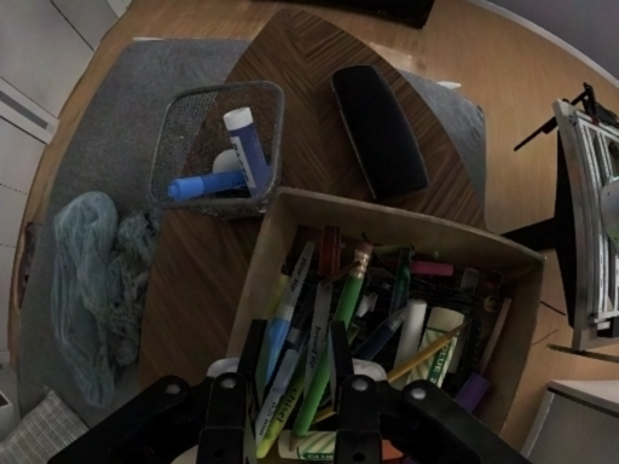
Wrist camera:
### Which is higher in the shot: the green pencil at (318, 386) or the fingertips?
the fingertips

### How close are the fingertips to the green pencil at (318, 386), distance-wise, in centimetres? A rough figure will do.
9 cm

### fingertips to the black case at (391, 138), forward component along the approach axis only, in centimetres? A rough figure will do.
16 cm

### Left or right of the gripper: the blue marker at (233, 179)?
left

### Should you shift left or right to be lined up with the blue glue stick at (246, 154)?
left

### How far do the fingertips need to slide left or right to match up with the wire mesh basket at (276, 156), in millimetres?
left by 16 mm

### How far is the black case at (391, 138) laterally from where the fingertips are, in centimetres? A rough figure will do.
right by 8 cm

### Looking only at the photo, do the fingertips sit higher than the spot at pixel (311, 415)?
yes

